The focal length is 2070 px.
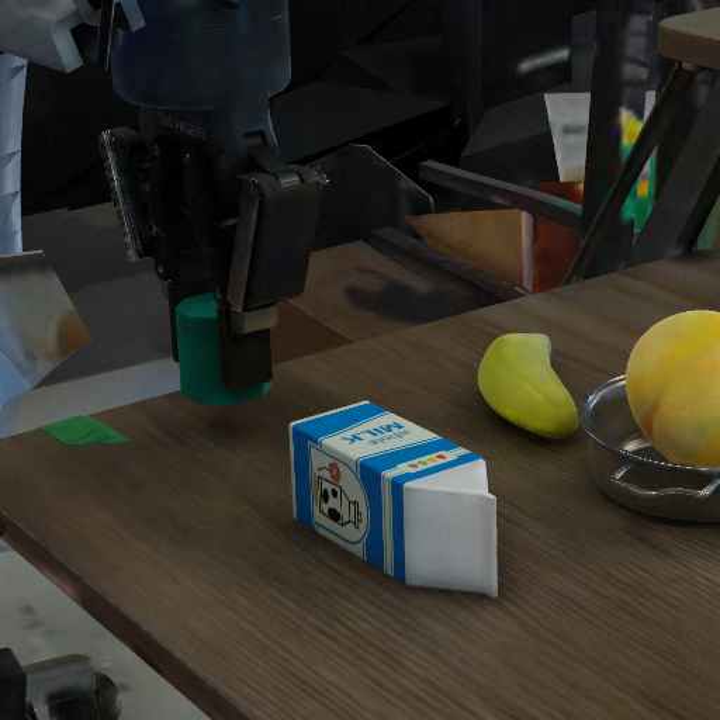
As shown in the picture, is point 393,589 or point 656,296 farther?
point 656,296

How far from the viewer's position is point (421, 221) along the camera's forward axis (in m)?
2.40

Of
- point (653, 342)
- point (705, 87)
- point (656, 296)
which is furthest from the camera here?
point (705, 87)

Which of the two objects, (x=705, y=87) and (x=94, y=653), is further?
(x=94, y=653)

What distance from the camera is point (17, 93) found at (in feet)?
5.06

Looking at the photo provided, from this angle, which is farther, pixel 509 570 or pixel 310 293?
pixel 310 293

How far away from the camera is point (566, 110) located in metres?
2.75

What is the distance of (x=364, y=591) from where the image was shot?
76.4cm

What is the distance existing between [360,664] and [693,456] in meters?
0.18

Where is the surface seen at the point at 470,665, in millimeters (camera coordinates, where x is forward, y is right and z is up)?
(710, 38, -105)

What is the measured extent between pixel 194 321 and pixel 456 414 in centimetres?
12.5

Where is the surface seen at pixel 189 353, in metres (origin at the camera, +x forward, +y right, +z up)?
(0.891, -0.074, 0.003)

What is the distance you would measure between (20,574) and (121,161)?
1.47m

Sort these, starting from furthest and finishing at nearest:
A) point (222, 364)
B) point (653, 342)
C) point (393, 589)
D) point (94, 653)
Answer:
point (94, 653)
point (222, 364)
point (653, 342)
point (393, 589)

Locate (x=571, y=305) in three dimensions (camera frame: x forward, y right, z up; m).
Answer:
(1.040, 0.106, 0.027)

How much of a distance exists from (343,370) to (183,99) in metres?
0.19

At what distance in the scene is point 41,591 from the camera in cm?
227.6

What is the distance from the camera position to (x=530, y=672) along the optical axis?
2.308ft

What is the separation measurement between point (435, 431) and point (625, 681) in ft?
0.74

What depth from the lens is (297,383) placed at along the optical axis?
3.150 feet

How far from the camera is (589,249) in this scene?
3.528 feet

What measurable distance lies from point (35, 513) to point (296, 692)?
0.19m

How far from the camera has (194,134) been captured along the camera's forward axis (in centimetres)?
85.7
